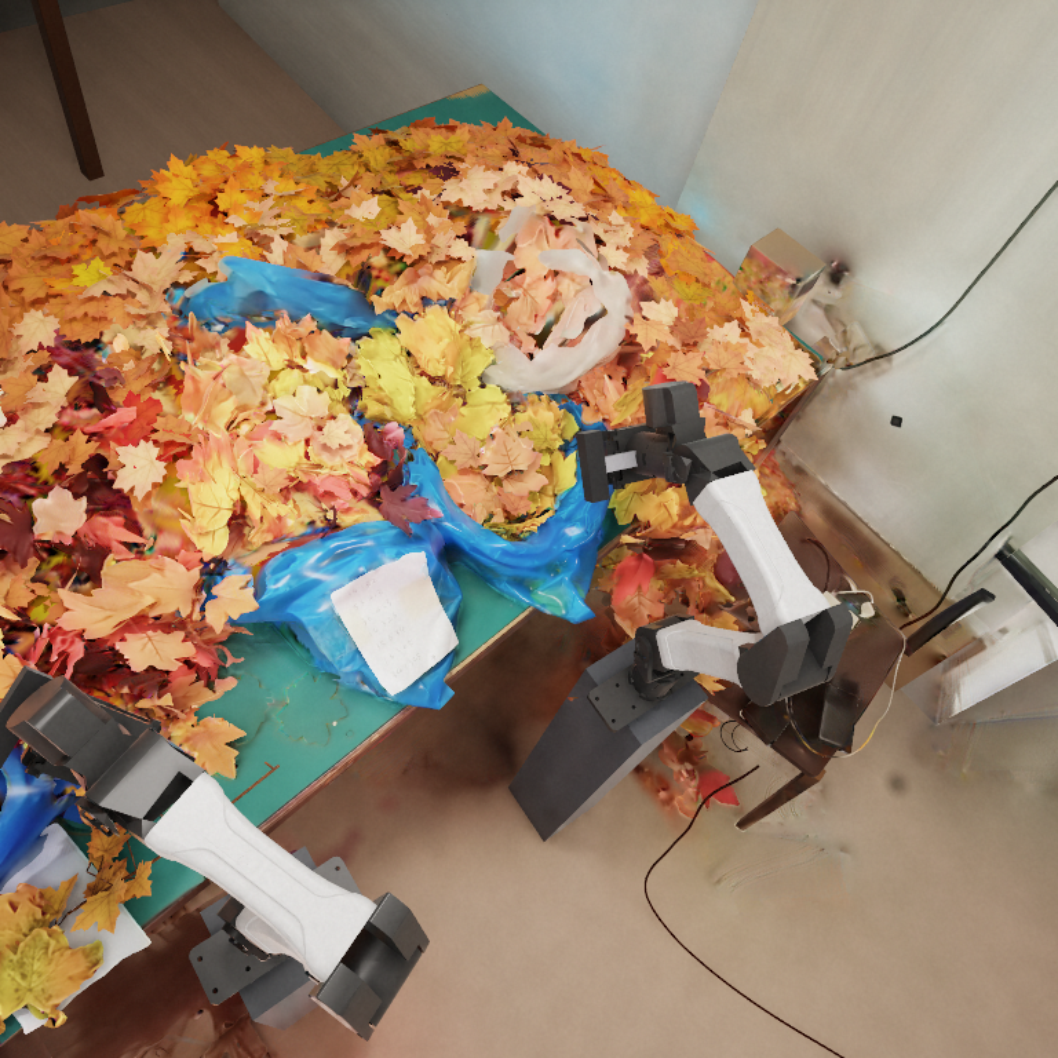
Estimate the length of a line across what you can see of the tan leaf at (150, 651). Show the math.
Actual size: about 8.6 cm
Endpoints: (124, 655), (192, 646)
Size in the image = sqrt((192 - 124)^2 + (655 - 646)^2) = 69 px
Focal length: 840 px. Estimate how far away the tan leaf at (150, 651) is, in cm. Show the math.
Depth = focal length * actual size / size in the image = 840 * 8.6 / 69 = 104.7 cm
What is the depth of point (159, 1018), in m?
1.529
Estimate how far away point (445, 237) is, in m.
1.490
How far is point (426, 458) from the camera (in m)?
1.309
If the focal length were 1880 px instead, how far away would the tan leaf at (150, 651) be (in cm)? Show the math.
Depth = focal length * actual size / size in the image = 1880 * 8.6 / 69 = 234.3 cm
